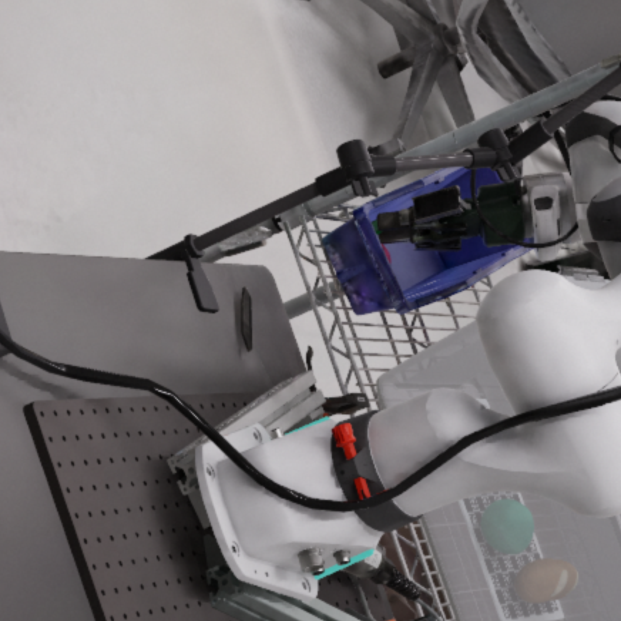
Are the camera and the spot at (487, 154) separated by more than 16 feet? no
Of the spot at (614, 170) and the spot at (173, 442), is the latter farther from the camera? no
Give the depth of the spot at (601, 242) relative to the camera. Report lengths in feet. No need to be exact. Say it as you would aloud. eleven feet
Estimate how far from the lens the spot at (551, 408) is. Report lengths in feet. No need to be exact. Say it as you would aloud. ten feet
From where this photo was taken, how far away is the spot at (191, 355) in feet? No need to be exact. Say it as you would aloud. eleven feet
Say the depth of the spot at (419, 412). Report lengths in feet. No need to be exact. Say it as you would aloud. ten feet
